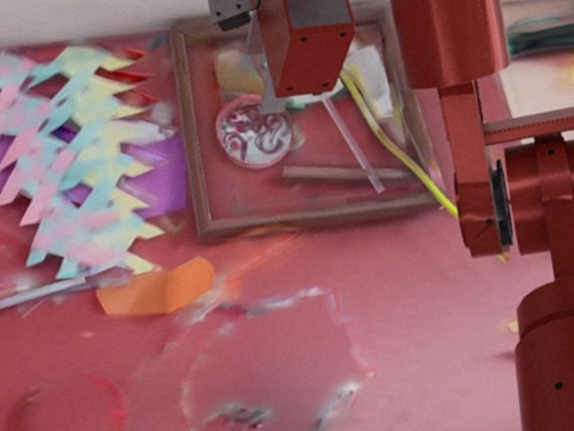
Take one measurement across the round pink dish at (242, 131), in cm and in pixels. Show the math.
Actual size ≈ 7.5 cm
Edge pixels: (219, 112), (286, 151)
Apparent size = sqrt((286 - 219)^2 + (151 - 112)^2) = 78 px
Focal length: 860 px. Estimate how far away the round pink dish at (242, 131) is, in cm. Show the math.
Distance = focal length * actual size / apparent size = 860 * 7.5 / 78 = 82.7 cm
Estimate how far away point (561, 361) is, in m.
0.415
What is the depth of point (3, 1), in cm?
78.8
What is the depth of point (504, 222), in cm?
50.5
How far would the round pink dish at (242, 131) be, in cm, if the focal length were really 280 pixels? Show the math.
Distance = focal length * actual size / apparent size = 280 * 7.5 / 78 = 26.9 cm
